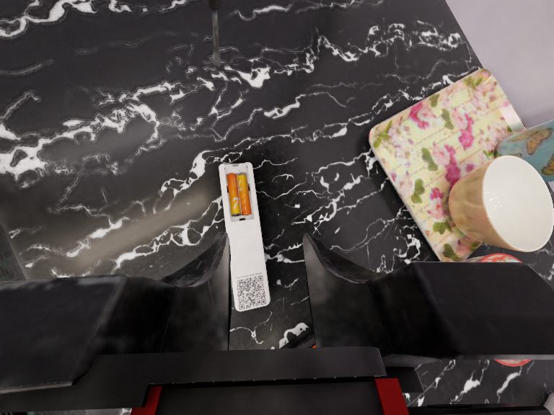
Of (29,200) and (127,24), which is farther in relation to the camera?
(127,24)

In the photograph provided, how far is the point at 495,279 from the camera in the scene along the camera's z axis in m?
0.032

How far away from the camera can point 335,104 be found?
284mm

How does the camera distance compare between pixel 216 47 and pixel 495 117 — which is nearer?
pixel 216 47

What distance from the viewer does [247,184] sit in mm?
219

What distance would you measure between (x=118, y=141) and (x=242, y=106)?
0.462ft

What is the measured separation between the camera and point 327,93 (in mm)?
283

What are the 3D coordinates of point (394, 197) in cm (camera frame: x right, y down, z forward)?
(16.3, -1.3, 28.2)

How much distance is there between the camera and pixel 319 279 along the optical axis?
0.096 m

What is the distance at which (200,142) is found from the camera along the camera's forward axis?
233 millimetres

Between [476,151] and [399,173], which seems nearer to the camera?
[399,173]

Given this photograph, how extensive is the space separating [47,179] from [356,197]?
33.2 cm

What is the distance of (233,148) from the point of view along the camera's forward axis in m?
0.240

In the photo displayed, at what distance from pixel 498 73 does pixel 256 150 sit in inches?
18.74

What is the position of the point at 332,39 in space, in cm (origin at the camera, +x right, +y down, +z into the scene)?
(8.1, -24.8, 30.0)

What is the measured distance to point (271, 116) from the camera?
0.258m

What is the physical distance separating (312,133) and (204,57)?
0.533 ft
